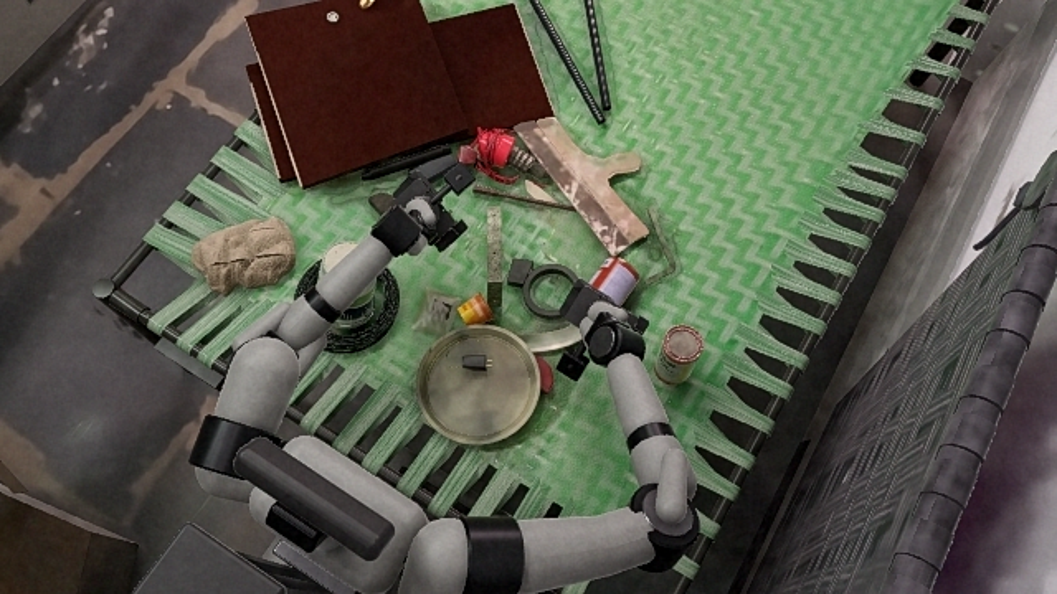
Edge to edge, how wide is the round tray at (441,391)?
A) 0.4 ft B) 0.7 ft

B

The brown panel at (494,53) and the black wire coil at (341,344): which is further from the camera?
A) the black wire coil B) the brown panel

B

